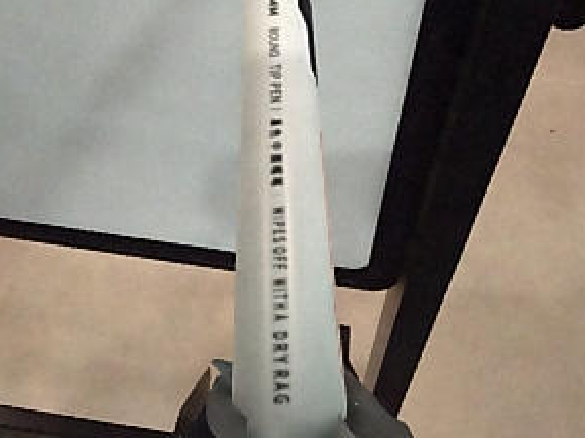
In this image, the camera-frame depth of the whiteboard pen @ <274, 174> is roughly 10.4 cm.
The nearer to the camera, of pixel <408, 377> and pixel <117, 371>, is pixel <408, 377>.
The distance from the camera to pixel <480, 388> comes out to 102.3 cm.
